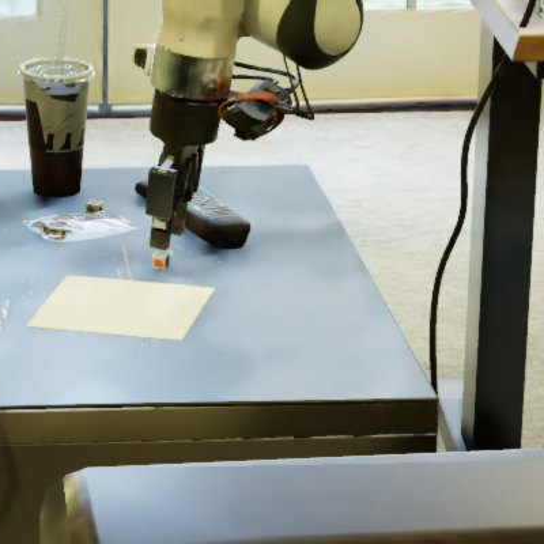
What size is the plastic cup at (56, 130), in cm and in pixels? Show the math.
True size ≈ 14.4 cm
Opposite edges: (56, 84), (56, 197)
Size in the image = 197 − 84 = 113 px
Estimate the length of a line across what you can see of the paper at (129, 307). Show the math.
True size ≈ 16.5 cm
Opposite edges: (46, 300), (198, 314)
Size in the image = √((198 − 46)² + (314 − 300)²) = 153 px
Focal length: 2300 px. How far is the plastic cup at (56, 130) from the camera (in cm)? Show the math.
Distance = focal length × true size / size in the image = 2300 × 14.4 / 113 = 293.1 cm
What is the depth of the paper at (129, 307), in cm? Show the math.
Distance = focal length × true size / size in the image = 2300 × 16.5 / 153 = 248.0 cm
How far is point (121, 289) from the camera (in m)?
2.497
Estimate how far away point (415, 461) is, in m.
1.165
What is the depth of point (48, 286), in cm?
251.1
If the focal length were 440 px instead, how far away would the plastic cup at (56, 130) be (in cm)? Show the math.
Distance = focal length × true size / size in the image = 440 × 14.4 / 113 = 56.1 cm
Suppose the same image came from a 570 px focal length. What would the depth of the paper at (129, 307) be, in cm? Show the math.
Distance = focal length × true size / size in the image = 570 × 16.5 / 153 = 61.5 cm
